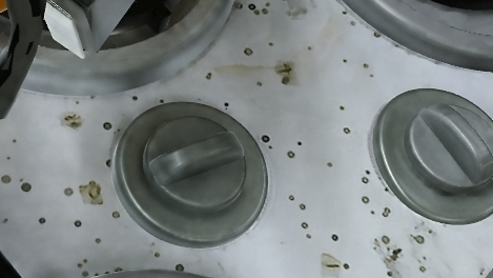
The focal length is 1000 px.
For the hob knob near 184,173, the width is four centimetres.
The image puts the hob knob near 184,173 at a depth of thirty-two centimetres.
